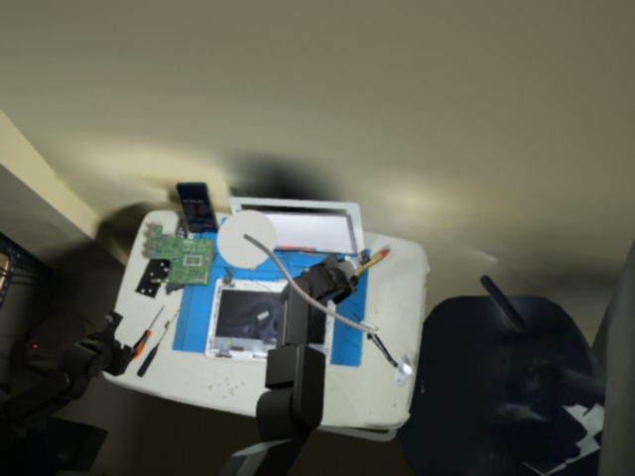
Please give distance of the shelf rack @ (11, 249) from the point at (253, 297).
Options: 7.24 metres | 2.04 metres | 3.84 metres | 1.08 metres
1.08 metres
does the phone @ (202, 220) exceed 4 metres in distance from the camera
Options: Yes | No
No
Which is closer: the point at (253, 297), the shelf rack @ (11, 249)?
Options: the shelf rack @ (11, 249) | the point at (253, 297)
the point at (253, 297)
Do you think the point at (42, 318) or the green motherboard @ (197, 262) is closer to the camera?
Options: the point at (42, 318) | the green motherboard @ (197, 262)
the green motherboard @ (197, 262)
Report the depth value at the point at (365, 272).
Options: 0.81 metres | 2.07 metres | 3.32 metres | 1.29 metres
2.07 metres
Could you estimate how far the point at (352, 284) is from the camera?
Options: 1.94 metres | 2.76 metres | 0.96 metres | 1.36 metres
1.94 metres
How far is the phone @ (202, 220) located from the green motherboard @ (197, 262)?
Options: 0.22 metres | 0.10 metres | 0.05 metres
0.10 metres
